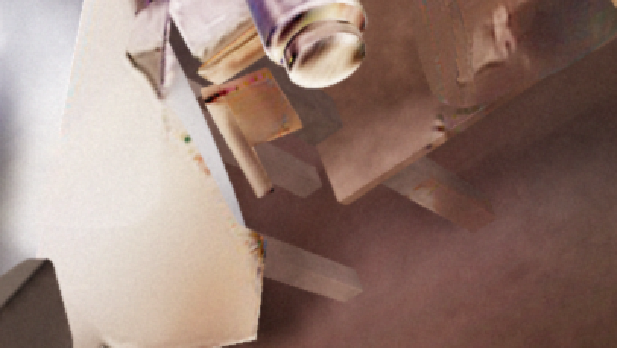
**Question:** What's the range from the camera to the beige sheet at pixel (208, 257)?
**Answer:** 1.18 meters

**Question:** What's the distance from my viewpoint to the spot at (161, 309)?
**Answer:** 1.25 meters

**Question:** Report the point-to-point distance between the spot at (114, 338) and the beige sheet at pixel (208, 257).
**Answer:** 0.20 meters

